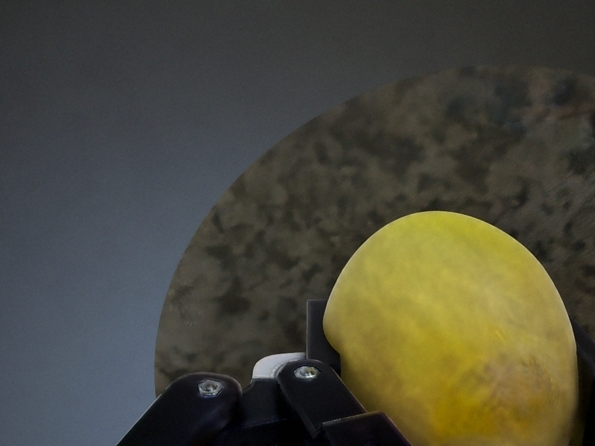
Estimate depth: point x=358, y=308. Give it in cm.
13.0

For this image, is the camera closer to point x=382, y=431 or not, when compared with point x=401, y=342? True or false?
true

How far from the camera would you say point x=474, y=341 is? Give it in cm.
11.7

